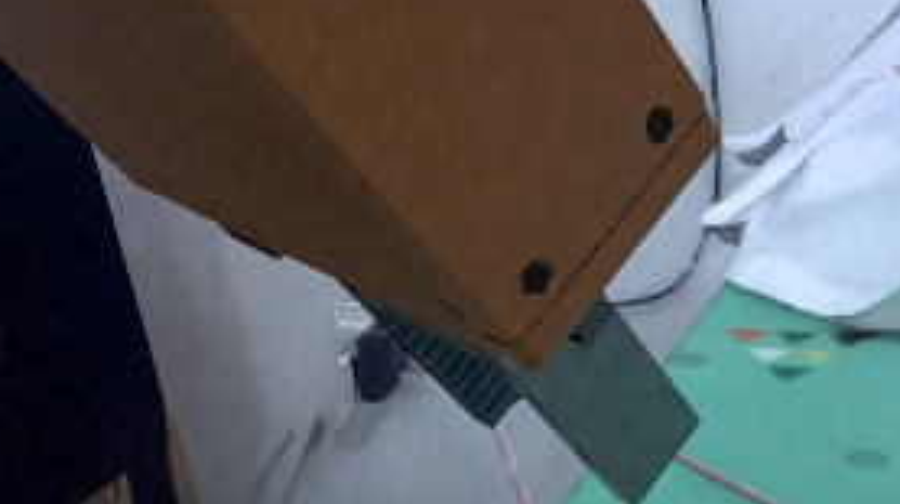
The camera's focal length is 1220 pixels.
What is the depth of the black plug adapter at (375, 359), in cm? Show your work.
Real size ≈ 7.4 cm
Opposite edges: (375, 331), (375, 402)
Apparent size = 402 - 331 = 71 px
Depth = focal length * real size / apparent size = 1220 * 7.4 / 71 = 127.2 cm
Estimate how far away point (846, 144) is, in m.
0.625
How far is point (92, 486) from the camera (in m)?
1.046
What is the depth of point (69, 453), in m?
1.024
